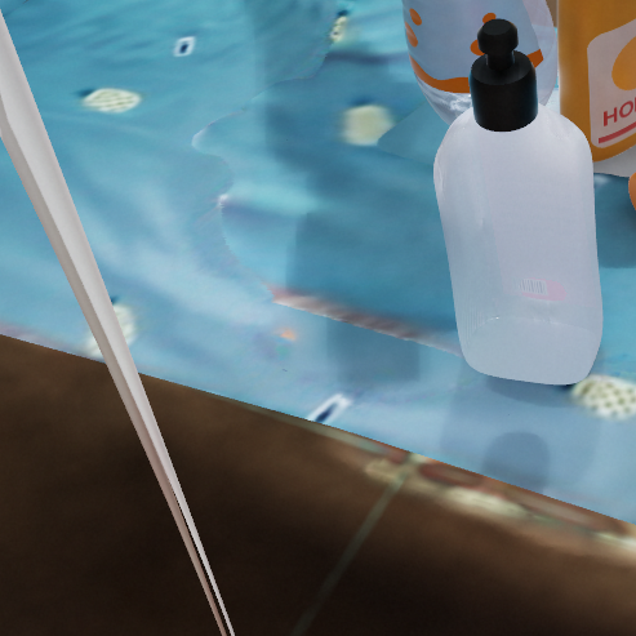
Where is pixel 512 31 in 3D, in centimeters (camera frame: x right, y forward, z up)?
(9.5, 82.7, 13.9)

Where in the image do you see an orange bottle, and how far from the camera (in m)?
(623,49), 1.027 m

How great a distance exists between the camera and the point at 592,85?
3.400ft

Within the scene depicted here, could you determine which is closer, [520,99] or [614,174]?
[520,99]

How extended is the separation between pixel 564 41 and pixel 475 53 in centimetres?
6.3

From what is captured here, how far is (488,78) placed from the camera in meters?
0.839

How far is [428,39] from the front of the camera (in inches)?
39.51

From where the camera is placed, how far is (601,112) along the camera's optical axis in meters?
1.052

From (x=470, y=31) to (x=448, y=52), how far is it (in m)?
0.020

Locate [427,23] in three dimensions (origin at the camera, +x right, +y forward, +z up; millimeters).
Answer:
(64, 996, 172)

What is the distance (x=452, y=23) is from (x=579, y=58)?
89 mm

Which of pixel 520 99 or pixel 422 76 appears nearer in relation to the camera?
pixel 520 99

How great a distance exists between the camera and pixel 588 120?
1055 mm

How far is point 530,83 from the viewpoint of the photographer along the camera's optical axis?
0.840 meters

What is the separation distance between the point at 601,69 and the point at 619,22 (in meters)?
0.031

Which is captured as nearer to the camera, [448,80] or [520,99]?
[520,99]

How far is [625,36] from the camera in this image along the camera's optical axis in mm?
1021

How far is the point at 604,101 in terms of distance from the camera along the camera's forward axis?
1.046 meters
